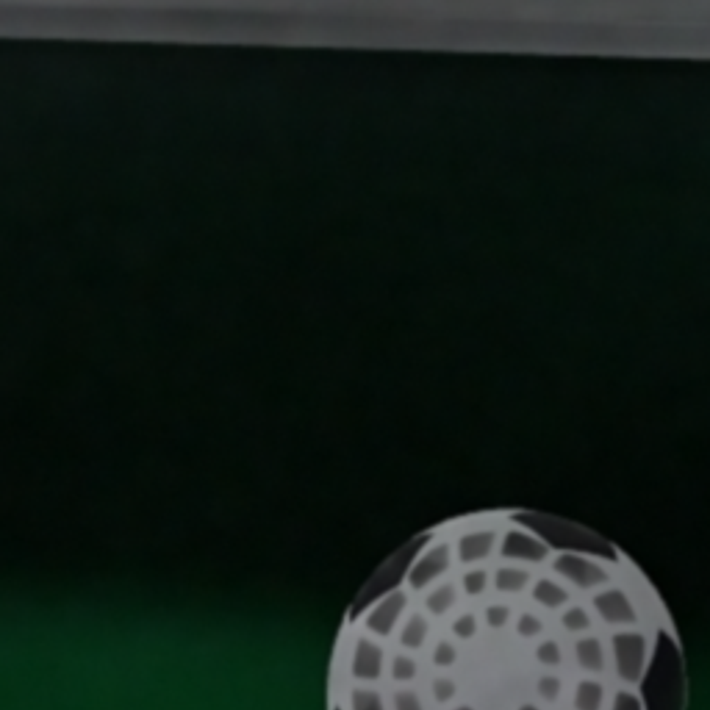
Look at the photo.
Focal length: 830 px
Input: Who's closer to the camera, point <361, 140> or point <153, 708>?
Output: point <153, 708>
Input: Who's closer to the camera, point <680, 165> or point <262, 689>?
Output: point <262, 689>
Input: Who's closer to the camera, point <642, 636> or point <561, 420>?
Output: point <642, 636>
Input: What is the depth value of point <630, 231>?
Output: 23.2 centimetres
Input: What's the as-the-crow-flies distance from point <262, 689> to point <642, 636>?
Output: 9.8 centimetres
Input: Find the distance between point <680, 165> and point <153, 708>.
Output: 20.1 centimetres
